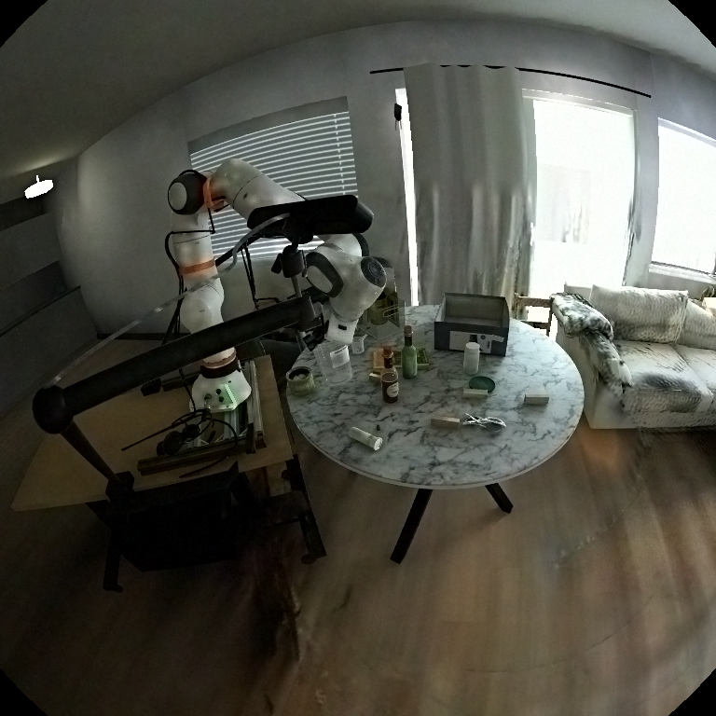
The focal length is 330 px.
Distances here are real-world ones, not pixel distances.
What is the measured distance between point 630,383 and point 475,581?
1.33 metres

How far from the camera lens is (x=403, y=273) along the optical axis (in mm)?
2414

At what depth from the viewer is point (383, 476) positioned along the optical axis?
72.4 cm

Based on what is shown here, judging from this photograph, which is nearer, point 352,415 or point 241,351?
point 352,415

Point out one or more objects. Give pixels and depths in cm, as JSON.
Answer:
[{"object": "yellow-green tub", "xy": [298, 392], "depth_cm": 101.6}, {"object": "brown sauce bottle", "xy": [391, 394], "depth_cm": 93.2}]

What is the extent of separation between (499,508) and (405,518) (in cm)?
45.3

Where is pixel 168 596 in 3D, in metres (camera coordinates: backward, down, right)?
(-1.024, 1.080, -0.861)

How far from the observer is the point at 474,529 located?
126.6 centimetres

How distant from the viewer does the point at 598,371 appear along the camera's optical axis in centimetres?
141.1

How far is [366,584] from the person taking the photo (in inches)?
43.71

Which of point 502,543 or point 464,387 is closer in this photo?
point 464,387

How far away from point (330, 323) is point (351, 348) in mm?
544

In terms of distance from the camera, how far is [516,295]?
6.355ft

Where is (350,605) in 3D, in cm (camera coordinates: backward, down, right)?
(-103.1, 97.6, -3.1)

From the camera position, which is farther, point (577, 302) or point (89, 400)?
point (577, 302)

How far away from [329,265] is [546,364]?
2.767 feet

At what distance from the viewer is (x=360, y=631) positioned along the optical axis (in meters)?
0.93

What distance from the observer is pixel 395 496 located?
149.0cm
